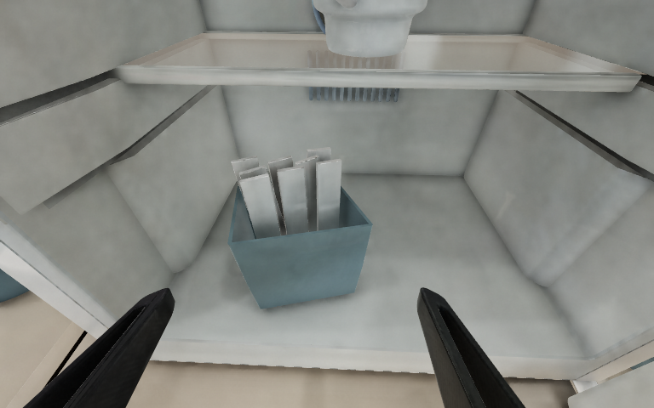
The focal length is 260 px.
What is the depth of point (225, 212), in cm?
28.3
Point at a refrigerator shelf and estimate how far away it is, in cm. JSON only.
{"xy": [244, 53], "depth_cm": 17.7}
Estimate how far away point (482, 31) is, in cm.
23.4
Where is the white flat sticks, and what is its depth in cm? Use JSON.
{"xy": [286, 211], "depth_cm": 18.4}
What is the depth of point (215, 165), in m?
0.268
